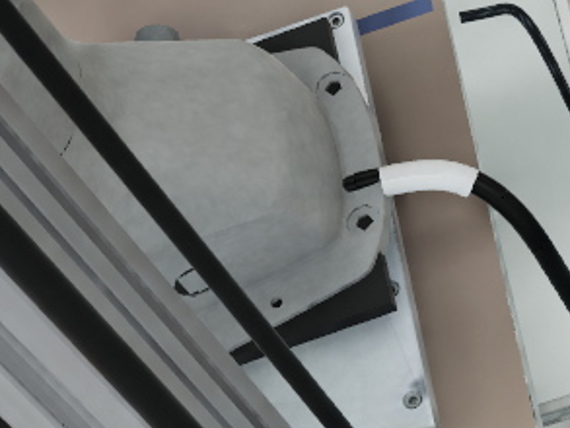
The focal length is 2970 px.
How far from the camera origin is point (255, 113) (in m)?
1.391

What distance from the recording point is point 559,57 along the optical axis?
2.325m

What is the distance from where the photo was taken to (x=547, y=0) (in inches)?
92.67

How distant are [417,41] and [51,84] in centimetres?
75.6

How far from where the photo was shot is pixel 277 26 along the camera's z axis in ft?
5.019

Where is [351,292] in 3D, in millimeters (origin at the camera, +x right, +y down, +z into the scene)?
(31, 37, 1403)

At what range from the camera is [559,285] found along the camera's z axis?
1.469 metres

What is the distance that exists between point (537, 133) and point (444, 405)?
3.046 ft

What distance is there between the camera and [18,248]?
0.670 m

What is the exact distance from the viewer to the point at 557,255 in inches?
57.22

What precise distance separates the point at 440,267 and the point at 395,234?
0.027 meters

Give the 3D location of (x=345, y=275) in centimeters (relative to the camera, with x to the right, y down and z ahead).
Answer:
(2.9, 2.9, 140.6)

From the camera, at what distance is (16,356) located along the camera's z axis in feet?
2.413

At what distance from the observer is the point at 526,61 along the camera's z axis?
91.88 inches

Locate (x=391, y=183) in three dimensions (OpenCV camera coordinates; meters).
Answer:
(0.051, -0.014, 1.417)

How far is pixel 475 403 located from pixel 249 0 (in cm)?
27.6
